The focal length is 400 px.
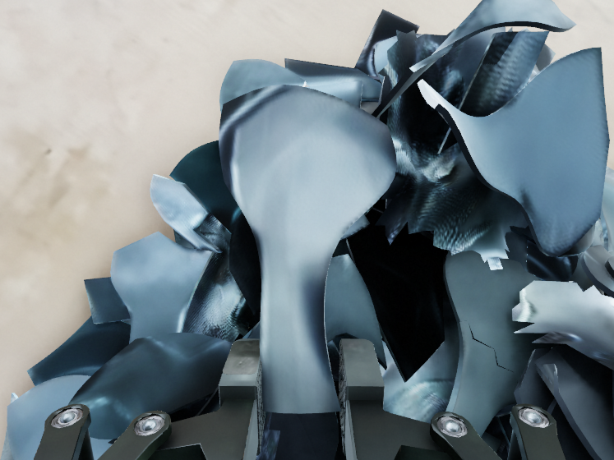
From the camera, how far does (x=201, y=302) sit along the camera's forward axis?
0.171 meters

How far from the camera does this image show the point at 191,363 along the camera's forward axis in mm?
131

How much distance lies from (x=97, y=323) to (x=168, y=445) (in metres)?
0.116

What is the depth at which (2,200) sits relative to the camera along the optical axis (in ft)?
0.647

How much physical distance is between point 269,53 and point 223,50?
0.079 ft

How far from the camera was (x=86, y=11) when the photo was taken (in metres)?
0.220

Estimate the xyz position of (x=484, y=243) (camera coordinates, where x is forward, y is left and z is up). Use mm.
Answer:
(140, -61, -5)

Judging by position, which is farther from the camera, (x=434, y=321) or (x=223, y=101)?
(x=223, y=101)

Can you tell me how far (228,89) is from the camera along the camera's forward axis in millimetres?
178

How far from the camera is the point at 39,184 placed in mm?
199

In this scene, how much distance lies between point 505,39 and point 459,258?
68 mm

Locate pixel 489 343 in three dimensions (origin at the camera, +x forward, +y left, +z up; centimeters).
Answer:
(12.0, -5.4, -3.4)

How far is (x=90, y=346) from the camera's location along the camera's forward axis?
0.166 m

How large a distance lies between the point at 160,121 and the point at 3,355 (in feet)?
0.427

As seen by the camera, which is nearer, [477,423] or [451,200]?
[477,423]

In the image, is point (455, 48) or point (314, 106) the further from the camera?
point (455, 48)

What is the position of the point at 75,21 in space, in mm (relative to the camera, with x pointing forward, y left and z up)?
(219, 125, 112)

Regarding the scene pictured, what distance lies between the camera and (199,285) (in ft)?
0.572

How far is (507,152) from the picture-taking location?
12.1 centimetres

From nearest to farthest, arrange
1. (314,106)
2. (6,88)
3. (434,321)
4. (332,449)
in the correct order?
(314,106) → (434,321) → (332,449) → (6,88)

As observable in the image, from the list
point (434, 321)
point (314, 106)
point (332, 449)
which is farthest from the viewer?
point (332, 449)

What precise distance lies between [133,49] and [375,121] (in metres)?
0.170

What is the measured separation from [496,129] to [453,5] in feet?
0.461
